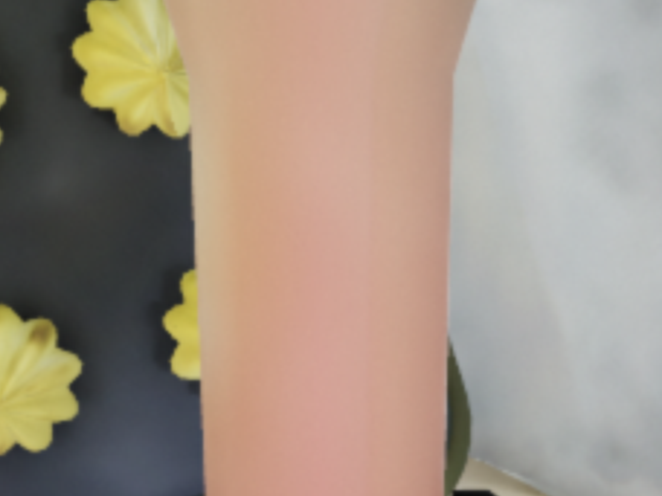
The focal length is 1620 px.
Work out how far the point at (68, 242) is from the camera's viewpoint. (Unit: inches) Round it. -> 14in.
Compute the depth difference, the yellow dough flower at (10, 366) minus the point at (268, 387). (Unit: inches) Round it. -> 10in.
Depth reading at the point at (33, 494) in inches? Round it. -> 15in.
What depth does the camera see the point at (312, 494) at in inches? Round it. -> 4in.
